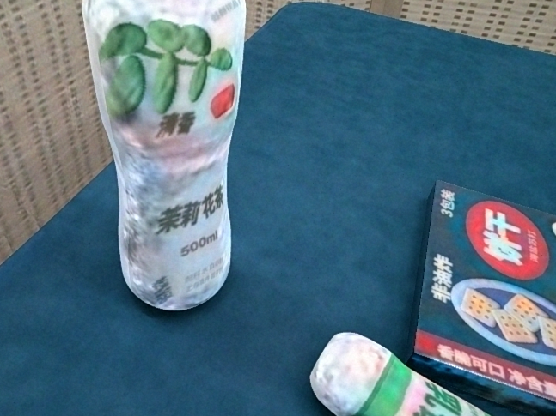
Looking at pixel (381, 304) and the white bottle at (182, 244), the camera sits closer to the white bottle at (182, 244).
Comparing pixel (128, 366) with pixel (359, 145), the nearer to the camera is pixel (128, 366).
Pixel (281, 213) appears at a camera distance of 13.6 inches.
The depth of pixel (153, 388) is 9.5 inches.
